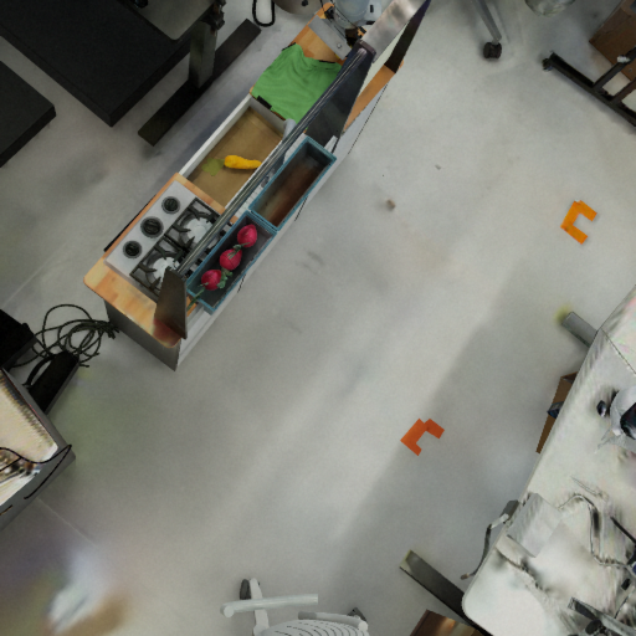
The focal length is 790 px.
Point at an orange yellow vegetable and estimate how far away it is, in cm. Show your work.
Position in the image: (214, 167)
Opposite edges: (201, 168), (258, 161)
Size in pixels = √((258 − 201)² + (168 − 161)²) = 57 px
Actual size ≈ 16.4 cm
Distance = focal length × actual size ÷ size in pixels = 790 × 16.4 ÷ 57 = 227.3 cm
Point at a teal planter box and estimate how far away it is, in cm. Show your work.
Position in the image: (290, 178)
Opposite edges: (277, 171), (307, 196)
Size in pixels = √((307 − 277)² + (196 − 171)²) = 39 px
Actual size ≈ 10.0 cm
Distance = focal length × actual size ÷ size in pixels = 790 × 10.0 ÷ 39 = 202.6 cm
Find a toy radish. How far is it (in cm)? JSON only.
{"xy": [215, 276], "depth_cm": 193.7}
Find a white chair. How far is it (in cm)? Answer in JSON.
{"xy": [354, 622], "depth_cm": 191.7}
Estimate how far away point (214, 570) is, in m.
2.49
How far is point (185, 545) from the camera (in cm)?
248.7
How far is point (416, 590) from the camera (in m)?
2.60
